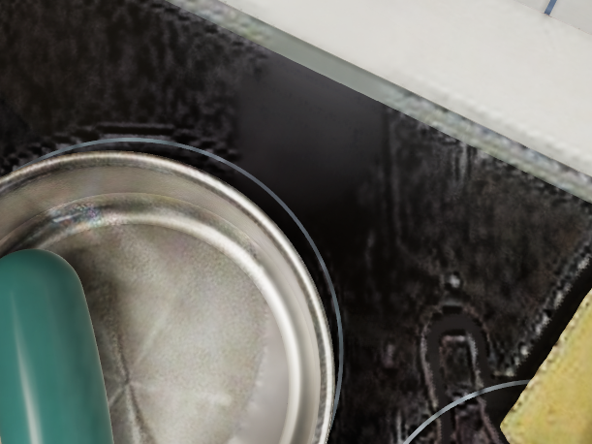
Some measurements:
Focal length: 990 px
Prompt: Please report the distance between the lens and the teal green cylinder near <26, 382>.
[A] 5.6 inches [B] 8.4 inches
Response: [B]

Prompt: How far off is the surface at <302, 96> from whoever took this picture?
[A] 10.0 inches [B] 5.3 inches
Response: [A]

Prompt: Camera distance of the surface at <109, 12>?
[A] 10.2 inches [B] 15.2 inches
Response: [A]

